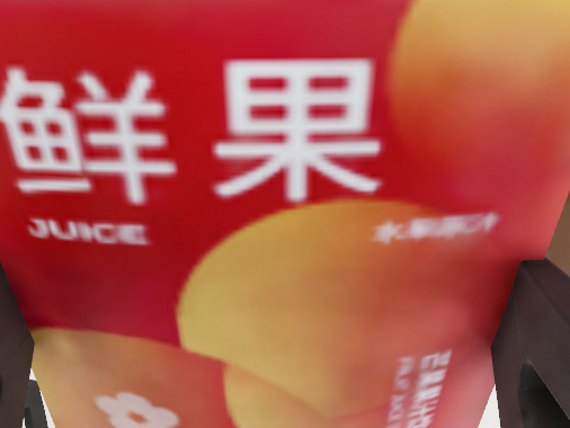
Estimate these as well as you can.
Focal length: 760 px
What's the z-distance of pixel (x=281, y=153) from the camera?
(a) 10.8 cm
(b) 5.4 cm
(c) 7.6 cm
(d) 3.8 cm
(c)
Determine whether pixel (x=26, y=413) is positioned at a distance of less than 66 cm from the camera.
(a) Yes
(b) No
(a)
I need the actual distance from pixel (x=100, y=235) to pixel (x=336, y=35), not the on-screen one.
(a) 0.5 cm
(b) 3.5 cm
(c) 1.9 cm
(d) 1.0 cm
(b)
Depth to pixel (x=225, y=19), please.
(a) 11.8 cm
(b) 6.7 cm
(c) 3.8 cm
(b)
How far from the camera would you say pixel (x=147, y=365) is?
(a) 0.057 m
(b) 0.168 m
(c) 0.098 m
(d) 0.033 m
(c)
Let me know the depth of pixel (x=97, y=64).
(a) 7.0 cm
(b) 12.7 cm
(a)
